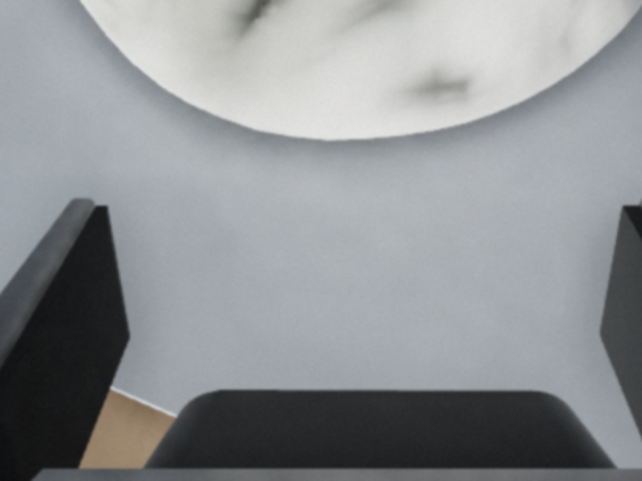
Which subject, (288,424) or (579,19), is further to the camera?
(579,19)

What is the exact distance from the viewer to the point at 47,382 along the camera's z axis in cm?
11.6

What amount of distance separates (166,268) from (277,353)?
0.030 metres

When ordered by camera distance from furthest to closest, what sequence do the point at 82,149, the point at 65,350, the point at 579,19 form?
the point at 82,149 > the point at 579,19 > the point at 65,350

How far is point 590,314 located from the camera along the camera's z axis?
175 mm

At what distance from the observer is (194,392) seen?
0.591ft

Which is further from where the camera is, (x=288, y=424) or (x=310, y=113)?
(x=310, y=113)

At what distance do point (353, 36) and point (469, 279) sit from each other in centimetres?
6.1

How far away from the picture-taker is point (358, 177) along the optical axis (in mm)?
178

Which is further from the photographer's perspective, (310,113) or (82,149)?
(82,149)

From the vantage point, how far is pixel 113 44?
0.181 meters

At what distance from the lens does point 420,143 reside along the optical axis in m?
0.177

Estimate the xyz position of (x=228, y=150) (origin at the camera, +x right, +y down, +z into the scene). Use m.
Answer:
(-0.020, -0.019, 0.179)

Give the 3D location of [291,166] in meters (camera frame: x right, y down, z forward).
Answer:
(-0.006, -0.016, 0.178)

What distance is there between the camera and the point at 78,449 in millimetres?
129

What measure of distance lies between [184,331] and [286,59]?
0.213 feet

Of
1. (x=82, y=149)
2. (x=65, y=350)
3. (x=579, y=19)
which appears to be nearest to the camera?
(x=65, y=350)

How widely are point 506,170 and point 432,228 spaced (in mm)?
20

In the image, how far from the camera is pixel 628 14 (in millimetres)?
163

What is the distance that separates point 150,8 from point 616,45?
97mm

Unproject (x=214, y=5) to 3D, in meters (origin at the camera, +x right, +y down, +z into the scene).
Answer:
(-0.019, -0.042, 0.147)

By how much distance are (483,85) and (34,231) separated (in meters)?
0.100

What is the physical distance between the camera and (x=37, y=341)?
4.45 inches
